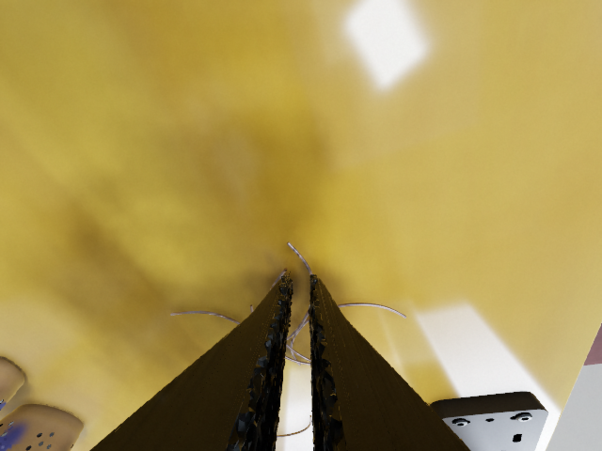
> Tell me how much more distant the point at column 567, row 209 is than the point at column 384, row 12.
Approx. 2.4 cm
> Along the viewing direction, how far away is the point at column 51, row 302?
Approx. 11.9 cm
> How far into the scene is the point at column 71, row 85, counting from the camera?
Approx. 6.9 cm
> The point at column 260, row 121 and the point at column 563, row 340: which of them is farther from the lens?
The point at column 563, row 340
> The point at column 5, row 313 is how far from the camera?
Approx. 12.6 cm
> Estimate the true distance between the point at column 5, row 313 and the point at column 71, row 85.
Approx. 15.8 cm
